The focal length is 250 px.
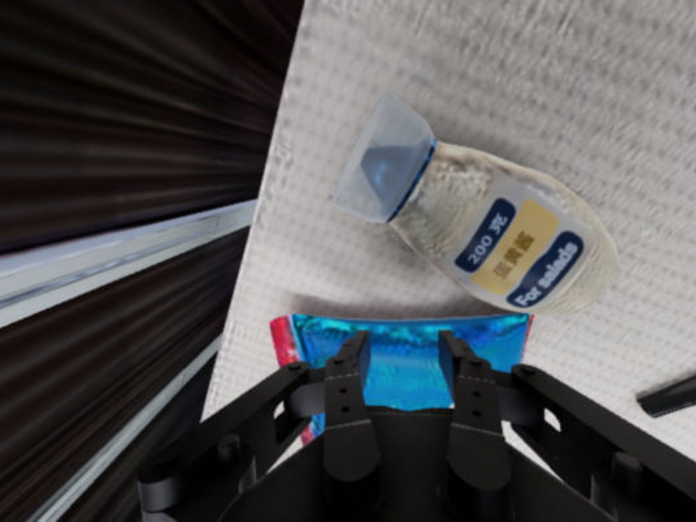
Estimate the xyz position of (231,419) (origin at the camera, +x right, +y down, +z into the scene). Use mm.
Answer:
(-35, 49, 81)

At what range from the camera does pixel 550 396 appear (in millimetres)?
74

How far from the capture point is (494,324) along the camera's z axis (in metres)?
0.152

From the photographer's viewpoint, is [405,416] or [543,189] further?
[543,189]

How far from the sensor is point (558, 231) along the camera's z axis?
106 mm

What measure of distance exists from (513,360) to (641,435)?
101mm

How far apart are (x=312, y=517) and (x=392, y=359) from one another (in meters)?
0.115

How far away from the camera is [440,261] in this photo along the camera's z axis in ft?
0.409

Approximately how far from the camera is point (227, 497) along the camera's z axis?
0.064 meters

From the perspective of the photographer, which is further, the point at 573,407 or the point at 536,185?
the point at 536,185

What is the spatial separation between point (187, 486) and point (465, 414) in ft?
0.239

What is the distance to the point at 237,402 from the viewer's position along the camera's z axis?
8.9 cm

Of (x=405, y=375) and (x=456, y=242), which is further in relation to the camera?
(x=405, y=375)

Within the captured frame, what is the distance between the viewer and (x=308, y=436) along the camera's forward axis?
0.207 meters

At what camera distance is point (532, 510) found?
0.045 meters

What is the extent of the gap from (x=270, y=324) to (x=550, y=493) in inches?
6.15

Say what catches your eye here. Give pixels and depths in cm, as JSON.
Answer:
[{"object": "black marker cap", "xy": [686, 388], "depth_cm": 15.4}, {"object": "cream mayonnaise bottle", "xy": [504, 230], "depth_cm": 11.0}]

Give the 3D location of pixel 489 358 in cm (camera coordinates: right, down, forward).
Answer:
(9.2, 6.2, 14.8)
